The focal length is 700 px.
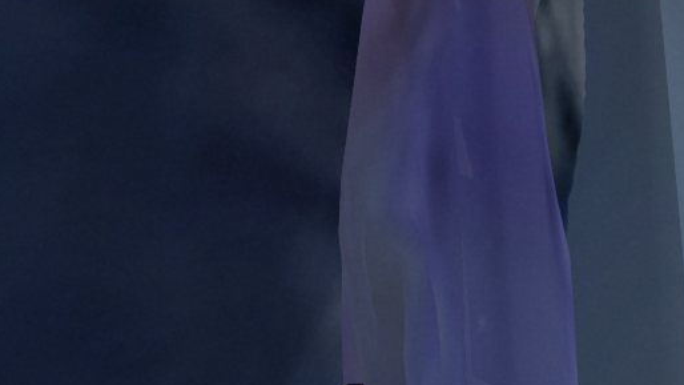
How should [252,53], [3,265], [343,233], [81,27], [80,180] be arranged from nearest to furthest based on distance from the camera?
[343,233] < [3,265] < [80,180] < [81,27] < [252,53]

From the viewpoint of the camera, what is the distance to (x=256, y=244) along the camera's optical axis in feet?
0.724

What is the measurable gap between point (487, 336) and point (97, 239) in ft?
0.458

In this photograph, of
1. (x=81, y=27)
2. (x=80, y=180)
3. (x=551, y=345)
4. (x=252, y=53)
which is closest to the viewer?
(x=551, y=345)

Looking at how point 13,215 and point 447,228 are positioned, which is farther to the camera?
point 13,215

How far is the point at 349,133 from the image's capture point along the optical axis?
0.372 ft

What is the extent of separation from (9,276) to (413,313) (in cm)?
11.0

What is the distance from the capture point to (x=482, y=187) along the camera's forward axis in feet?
0.209

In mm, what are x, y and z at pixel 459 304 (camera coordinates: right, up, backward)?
(10, -9, -60)

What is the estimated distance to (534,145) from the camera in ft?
0.217

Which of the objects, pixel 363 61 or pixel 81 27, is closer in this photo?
pixel 363 61

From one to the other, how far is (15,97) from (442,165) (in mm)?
139

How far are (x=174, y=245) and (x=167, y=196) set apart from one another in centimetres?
1.4

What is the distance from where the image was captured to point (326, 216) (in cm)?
25.7

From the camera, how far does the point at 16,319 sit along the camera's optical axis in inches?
6.08

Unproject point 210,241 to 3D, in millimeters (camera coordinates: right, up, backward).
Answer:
(-38, -14, -205)

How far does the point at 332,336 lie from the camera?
25.3 centimetres

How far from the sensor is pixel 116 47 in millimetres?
204

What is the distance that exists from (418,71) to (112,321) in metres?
0.113

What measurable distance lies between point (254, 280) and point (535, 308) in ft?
0.551

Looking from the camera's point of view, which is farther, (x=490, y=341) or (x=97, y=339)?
(x=97, y=339)

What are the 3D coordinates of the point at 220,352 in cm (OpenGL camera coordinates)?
(-3.5, -4.5, -20.2)

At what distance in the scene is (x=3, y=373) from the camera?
15.0 centimetres
